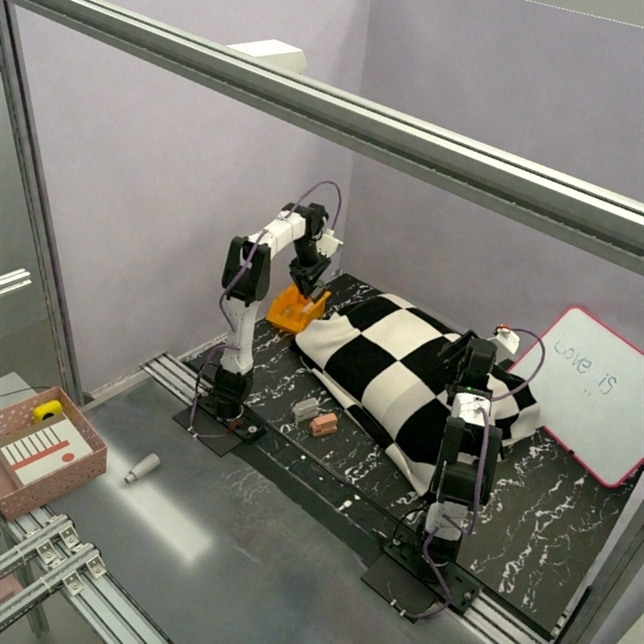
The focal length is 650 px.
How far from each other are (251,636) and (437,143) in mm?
997

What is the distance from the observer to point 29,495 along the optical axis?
4.409ft

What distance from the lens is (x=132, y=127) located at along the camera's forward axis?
1417 mm

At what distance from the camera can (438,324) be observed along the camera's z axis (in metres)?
1.755

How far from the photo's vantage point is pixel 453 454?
3.438 ft

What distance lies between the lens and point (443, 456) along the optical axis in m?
1.049

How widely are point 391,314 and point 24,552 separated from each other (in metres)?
1.035

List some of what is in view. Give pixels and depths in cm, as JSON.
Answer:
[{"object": "white grey stapler", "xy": [307, 406], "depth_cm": 164.1}, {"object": "pink stapler", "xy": [315, 428], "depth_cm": 160.1}, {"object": "white bottle", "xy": [149, 460], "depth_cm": 147.5}]

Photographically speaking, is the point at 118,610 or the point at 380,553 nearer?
the point at 118,610

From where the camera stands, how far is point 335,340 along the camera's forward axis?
5.689ft

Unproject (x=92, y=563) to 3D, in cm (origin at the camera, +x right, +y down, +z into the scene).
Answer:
(-45.3, 47.8, 128.1)

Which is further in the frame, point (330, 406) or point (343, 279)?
point (343, 279)

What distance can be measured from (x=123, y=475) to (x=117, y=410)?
21.1 centimetres

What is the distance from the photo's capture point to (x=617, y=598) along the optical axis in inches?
27.12

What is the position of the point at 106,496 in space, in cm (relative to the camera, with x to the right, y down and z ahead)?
(-47.3, 38.3, 142.2)

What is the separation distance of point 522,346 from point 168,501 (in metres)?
1.106

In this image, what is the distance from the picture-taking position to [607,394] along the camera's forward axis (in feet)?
5.310

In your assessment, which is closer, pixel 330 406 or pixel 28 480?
pixel 28 480
